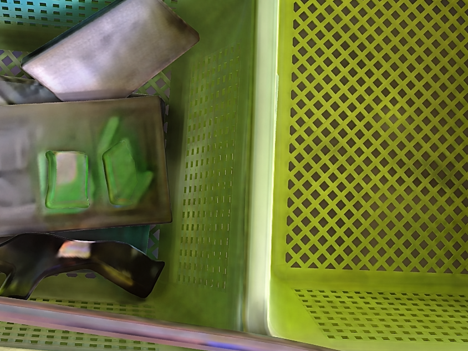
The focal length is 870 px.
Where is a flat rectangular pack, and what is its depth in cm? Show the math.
Pixel: (16, 182)
Opposite edges: (55, 102), (66, 231)
Size in pixels = sqrt((66 - 55)^2 + (231 - 102)^2) = 129 px
Real size ≈ 9.6 cm
Distance from the camera = focal length * real size / size in pixels = 870 * 9.6 / 129 = 64.7 cm
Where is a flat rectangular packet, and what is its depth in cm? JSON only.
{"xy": [123, 50], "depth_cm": 62.4}
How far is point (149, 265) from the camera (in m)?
0.642
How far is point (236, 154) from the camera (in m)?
0.562
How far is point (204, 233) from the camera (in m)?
0.602
